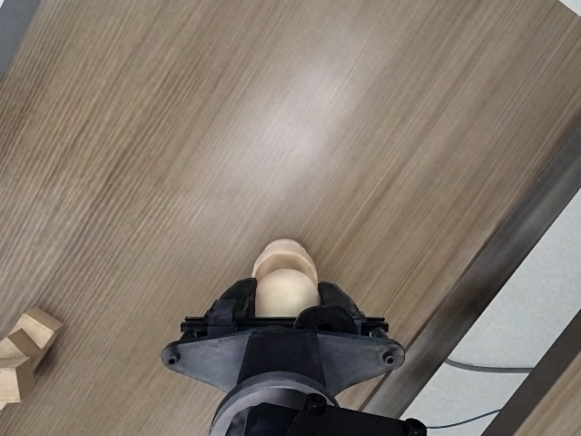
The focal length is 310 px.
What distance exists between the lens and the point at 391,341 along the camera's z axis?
0.427 ft

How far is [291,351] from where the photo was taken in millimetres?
114

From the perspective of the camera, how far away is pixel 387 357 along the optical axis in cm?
12.6

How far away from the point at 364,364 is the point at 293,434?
7.6 centimetres

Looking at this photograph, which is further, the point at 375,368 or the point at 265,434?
the point at 375,368

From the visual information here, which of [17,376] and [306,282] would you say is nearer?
[306,282]

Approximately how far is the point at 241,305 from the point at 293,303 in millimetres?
29

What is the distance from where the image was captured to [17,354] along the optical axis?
0.817ft

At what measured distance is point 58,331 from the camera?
0.273m

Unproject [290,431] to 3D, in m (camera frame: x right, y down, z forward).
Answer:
(0.000, 0.044, 0.064)

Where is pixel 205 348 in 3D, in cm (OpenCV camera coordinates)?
(-3.6, 5.5, 12.9)

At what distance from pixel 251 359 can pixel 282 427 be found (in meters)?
0.037

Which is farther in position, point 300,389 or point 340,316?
point 340,316

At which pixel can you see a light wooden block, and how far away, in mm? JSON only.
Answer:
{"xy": [48, 325], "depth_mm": 264}

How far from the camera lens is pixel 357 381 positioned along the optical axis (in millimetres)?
131

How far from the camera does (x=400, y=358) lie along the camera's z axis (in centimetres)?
13.0

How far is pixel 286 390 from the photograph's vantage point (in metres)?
0.082
